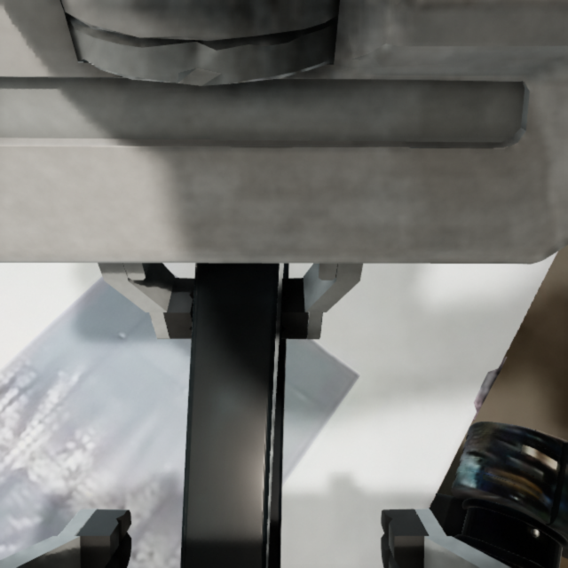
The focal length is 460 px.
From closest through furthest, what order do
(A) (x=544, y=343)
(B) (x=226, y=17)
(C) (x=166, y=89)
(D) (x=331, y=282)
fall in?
(B) (x=226, y=17) < (C) (x=166, y=89) < (D) (x=331, y=282) < (A) (x=544, y=343)

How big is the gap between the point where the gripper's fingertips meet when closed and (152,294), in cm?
8.3

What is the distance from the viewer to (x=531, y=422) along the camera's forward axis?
3.324 feet

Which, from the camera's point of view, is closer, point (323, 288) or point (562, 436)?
point (323, 288)

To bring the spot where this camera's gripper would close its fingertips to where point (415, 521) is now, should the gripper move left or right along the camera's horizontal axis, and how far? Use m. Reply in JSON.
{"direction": "right", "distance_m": 0.047}

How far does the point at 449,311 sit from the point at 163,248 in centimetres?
23.8

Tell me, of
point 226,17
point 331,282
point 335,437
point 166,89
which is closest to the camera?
point 226,17

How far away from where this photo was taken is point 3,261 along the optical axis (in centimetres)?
13.5

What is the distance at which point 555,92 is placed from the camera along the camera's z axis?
0.100m

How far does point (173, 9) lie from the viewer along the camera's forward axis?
7.7 cm

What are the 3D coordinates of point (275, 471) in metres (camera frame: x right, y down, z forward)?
(-0.003, 0.070, 0.174)

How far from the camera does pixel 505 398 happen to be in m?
1.039

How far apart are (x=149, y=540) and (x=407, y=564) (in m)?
0.168

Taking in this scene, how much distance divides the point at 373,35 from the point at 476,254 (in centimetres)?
7.1

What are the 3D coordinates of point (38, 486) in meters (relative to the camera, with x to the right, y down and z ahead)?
(-0.137, 0.113, 0.259)

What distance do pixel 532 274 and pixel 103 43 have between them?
1.068 ft

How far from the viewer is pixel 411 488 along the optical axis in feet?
0.850

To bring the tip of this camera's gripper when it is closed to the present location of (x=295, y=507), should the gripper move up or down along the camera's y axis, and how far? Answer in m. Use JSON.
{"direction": "down", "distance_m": 0.045}

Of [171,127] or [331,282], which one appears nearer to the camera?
[171,127]

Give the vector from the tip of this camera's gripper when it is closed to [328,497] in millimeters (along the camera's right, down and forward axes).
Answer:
(33, 40, 110)

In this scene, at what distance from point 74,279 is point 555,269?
4.049 feet

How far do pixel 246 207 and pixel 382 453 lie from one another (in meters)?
0.200

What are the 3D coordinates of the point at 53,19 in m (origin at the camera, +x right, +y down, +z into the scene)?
(-0.045, -0.051, 0.090)

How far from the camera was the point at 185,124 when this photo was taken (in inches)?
4.27

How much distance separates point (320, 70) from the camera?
0.097m

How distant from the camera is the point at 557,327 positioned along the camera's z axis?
3.705 ft

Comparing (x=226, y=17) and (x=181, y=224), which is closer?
(x=226, y=17)
